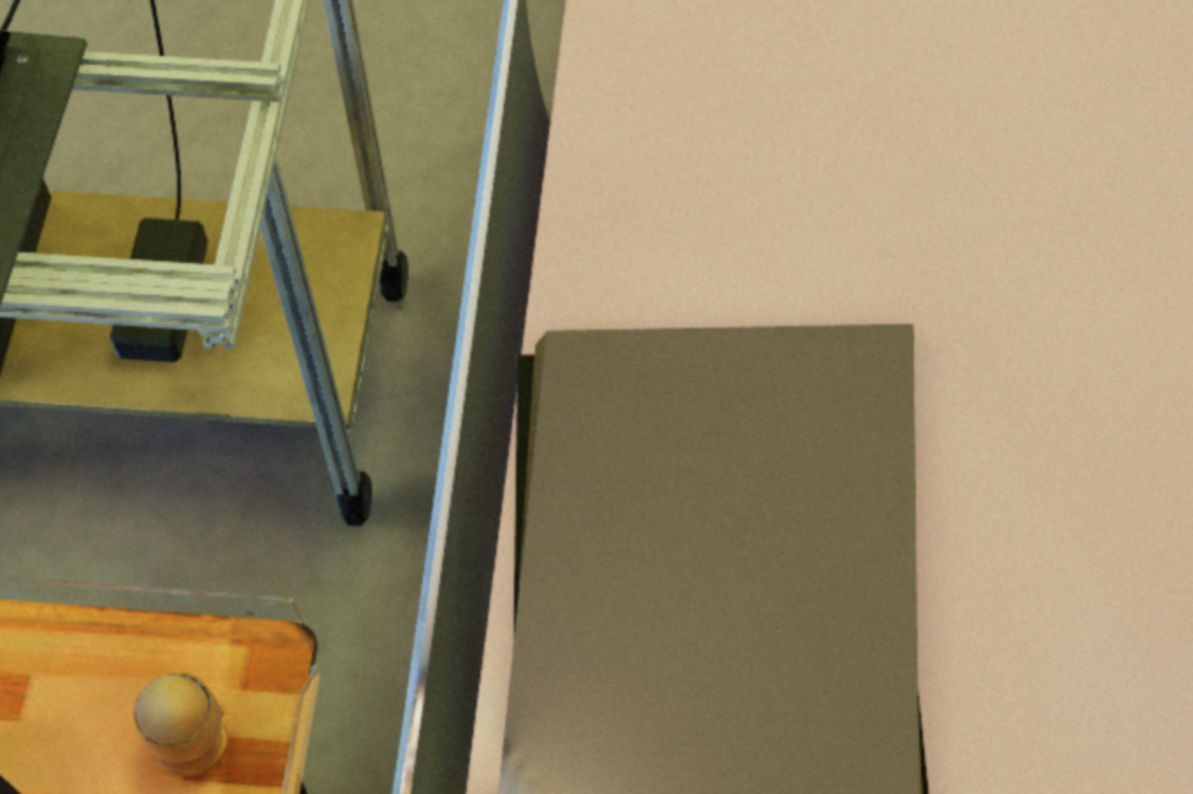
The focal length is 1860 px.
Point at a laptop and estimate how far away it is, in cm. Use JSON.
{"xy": [692, 637], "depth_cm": 96.6}
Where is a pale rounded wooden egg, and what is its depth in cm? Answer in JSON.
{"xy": [167, 707], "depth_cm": 105.5}
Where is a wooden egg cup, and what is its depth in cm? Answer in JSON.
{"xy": [190, 765], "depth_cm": 111.1}
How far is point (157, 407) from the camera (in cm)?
167.1
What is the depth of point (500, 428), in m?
1.444
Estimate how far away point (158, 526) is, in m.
1.803
